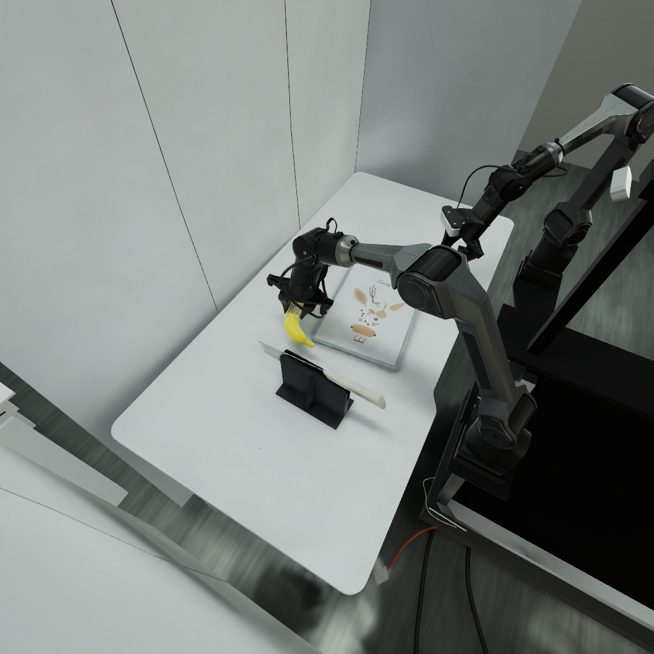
Operator: Between the yellow banana at <297, 334> and pixel <444, 355>, what's the distance?
A. 7.9 centimeters B. 13.2 centimeters C. 36.4 centimeters D. 21.9 centimeters
Robot: C
Operator: What's the extra depth of pixel <444, 355> beyond the black knife stand at <304, 384>?
A. 23.2 centimeters B. 12.4 centimeters
Robot: B
Operator: how far away is the black knife stand at <304, 384> from pixel <653, 124>
A. 85.4 centimeters B. 50.2 centimeters C. 29.5 centimeters
Robot: A
Operator: Compute the depth of the yellow banana at <297, 334> in camera coordinates.
A. 155.6 centimeters B. 84.8 centimeters
Robot: B
Operator: need distance pixel <306, 278> to pixel <605, 504>
A. 100.4 centimeters B. 27.1 centimeters C. 52.2 centimeters D. 14.1 centimeters
Robot: A
Operator: Depth ordering question: pixel <653, 124> in front of pixel <499, 389> relative to the camera?
A. No B. Yes
Robot: A
